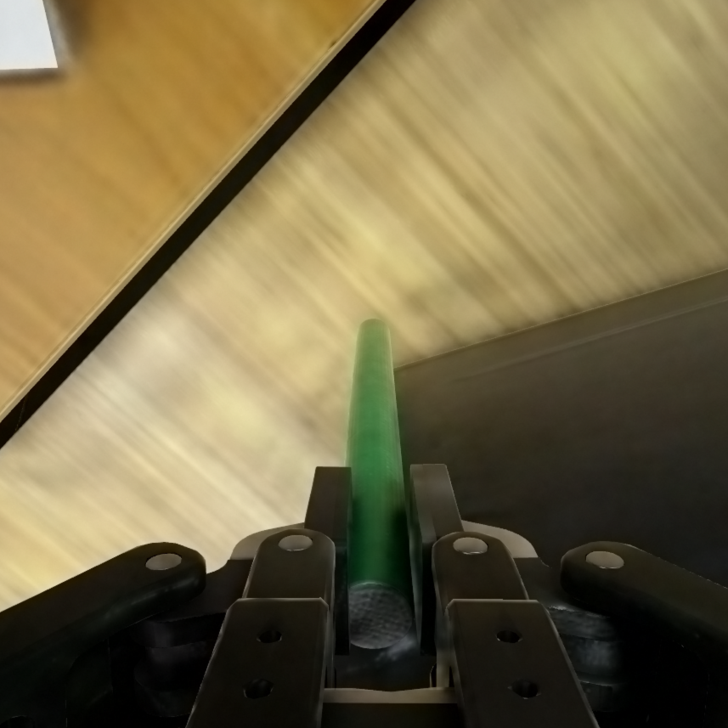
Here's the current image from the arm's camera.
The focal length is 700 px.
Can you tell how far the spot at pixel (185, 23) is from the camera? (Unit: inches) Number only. 9.6
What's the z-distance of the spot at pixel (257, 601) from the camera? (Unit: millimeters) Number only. 83
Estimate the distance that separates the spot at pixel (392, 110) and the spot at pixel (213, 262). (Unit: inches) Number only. 4.4
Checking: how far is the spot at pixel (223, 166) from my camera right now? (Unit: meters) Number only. 0.257
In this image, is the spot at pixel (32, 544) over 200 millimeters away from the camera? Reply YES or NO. YES
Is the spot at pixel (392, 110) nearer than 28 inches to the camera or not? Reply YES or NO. YES
